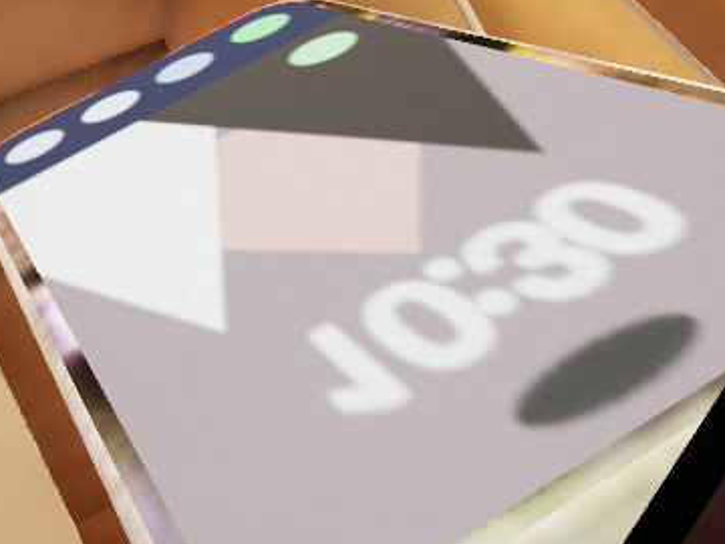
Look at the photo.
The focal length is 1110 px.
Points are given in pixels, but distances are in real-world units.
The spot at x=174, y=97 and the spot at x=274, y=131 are 1.7in apart.
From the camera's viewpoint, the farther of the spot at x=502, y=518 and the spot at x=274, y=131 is the spot at x=274, y=131.
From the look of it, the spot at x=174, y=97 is 8.1in from the camera.
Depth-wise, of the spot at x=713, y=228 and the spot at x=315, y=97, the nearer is the spot at x=713, y=228.
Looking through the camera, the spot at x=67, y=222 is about 6.8in away.
